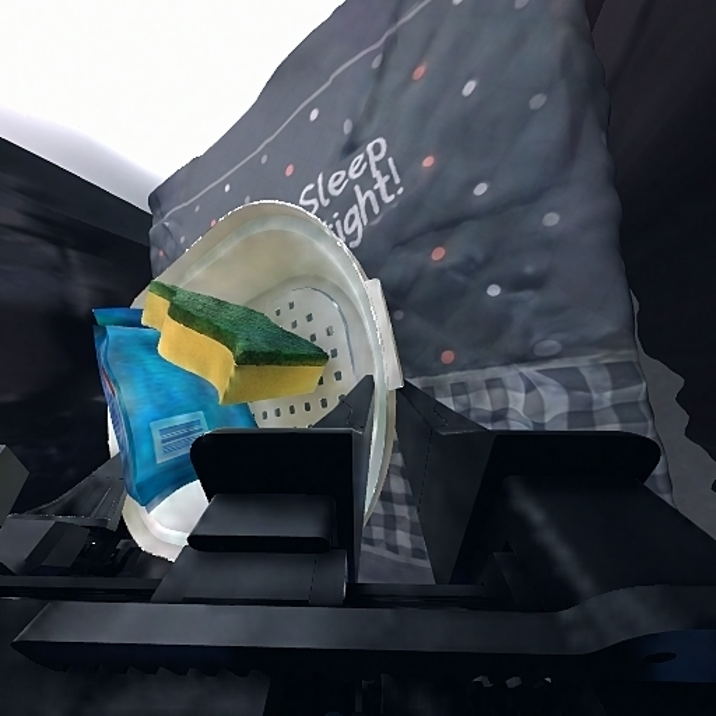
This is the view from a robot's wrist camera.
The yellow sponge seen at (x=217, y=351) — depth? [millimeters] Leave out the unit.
107

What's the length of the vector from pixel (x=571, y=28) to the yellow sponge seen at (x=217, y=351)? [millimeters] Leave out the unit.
265

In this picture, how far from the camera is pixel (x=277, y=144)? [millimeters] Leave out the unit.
229

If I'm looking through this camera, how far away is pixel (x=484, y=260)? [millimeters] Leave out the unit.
140

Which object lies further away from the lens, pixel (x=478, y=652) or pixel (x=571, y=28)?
pixel (x=571, y=28)

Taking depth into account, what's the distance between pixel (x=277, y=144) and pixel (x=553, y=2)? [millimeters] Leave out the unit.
226

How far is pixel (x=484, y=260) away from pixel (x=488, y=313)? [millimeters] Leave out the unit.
35

